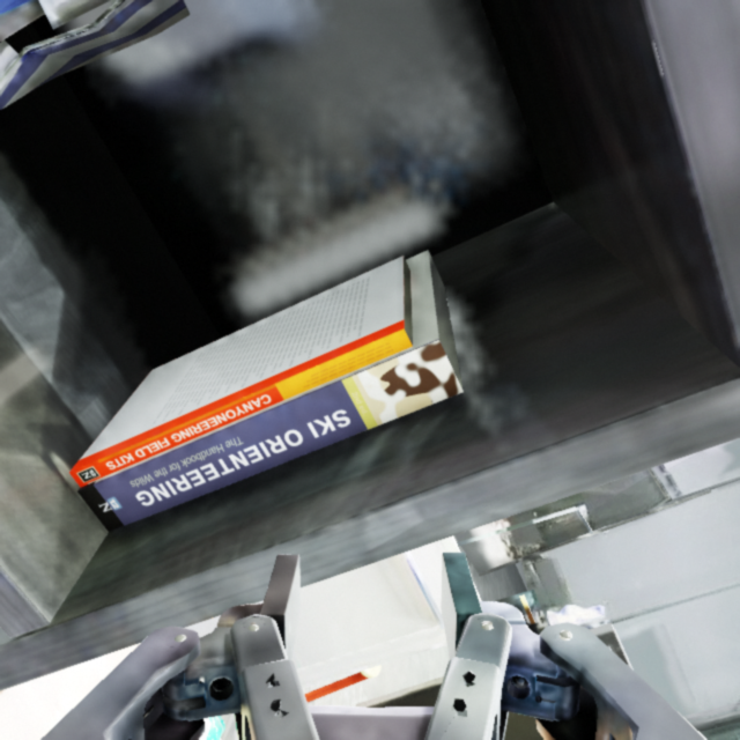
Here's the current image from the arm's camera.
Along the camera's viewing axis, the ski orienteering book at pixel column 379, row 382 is 342 millimetres out.
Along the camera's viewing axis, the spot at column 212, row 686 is 166 millimetres out.
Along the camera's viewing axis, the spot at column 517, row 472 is 275 millimetres out.
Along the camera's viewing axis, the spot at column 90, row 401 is 426 millimetres out.
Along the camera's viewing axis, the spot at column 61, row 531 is 360 millimetres out.
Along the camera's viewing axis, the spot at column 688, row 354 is 282 millimetres out.
